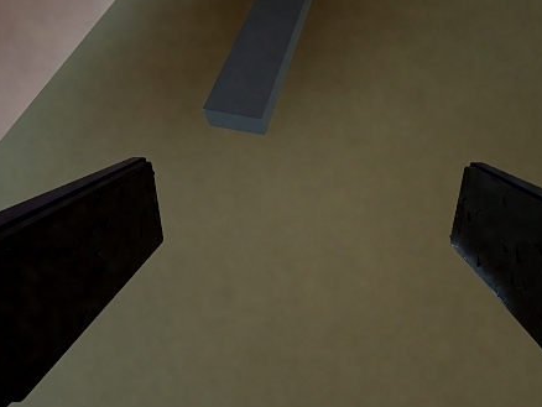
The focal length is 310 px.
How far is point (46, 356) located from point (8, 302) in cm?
1.3

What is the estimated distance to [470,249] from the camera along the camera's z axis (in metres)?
0.076

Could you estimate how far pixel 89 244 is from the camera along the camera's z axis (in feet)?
0.221

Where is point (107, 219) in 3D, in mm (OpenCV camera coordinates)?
(-33, 3, 71)

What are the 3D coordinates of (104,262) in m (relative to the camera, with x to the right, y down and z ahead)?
(-0.034, 0.012, 0.072)

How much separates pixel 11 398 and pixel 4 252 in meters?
0.022

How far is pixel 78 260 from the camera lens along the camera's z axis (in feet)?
0.211

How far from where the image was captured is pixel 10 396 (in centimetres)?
5.3

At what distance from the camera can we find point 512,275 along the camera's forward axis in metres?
0.060

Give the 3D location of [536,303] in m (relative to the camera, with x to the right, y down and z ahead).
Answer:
(0.052, 0.019, 0.053)

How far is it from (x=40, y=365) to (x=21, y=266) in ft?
0.056

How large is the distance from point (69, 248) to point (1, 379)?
0.067 ft

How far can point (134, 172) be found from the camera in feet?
0.269

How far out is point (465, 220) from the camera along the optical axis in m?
0.079

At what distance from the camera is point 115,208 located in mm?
75

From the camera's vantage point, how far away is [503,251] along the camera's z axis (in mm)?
62
